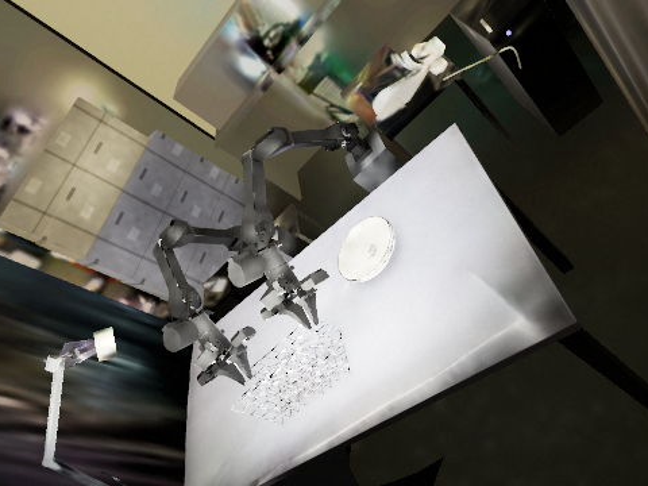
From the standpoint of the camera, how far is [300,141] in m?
1.145

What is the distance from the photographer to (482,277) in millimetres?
817

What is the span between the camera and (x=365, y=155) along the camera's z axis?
1.332m

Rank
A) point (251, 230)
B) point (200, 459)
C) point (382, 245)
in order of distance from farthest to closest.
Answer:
point (200, 459) > point (382, 245) > point (251, 230)

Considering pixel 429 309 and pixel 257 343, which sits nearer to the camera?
pixel 429 309

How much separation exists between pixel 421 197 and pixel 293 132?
375 millimetres

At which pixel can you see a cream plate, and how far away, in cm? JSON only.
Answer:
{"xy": [353, 259], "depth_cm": 111.6}

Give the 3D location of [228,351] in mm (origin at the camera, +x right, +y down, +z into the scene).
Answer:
(-233, 266, 1066)

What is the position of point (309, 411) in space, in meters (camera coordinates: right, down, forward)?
(-0.032, 0.391, 1.006)

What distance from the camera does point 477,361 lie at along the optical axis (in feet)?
2.449

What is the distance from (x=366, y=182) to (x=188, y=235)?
560 mm

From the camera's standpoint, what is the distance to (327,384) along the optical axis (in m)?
1.003

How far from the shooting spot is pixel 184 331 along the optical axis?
1020mm

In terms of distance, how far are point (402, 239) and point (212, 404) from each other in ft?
2.617

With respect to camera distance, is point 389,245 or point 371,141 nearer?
point 389,245

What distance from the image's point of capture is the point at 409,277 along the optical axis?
0.961 m

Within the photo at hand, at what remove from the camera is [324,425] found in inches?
37.36

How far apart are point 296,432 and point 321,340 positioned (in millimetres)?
219
